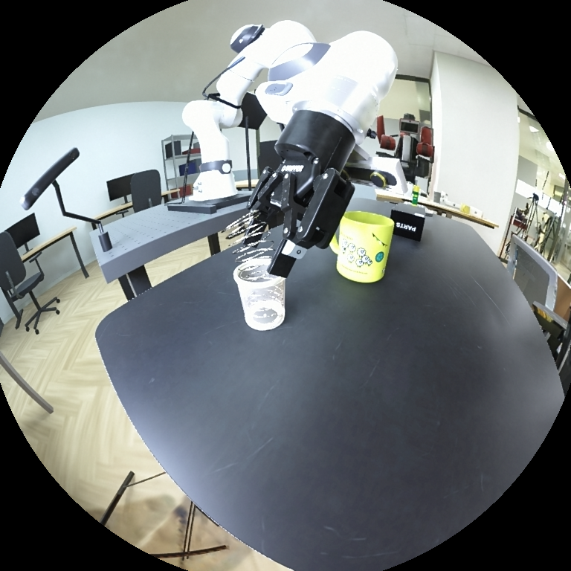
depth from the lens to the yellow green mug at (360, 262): 0.297 m.
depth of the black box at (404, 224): 0.491 m.
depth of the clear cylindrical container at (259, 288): 0.197 m.
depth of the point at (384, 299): 0.275 m.
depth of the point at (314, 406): 0.154 m.
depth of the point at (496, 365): 0.148 m.
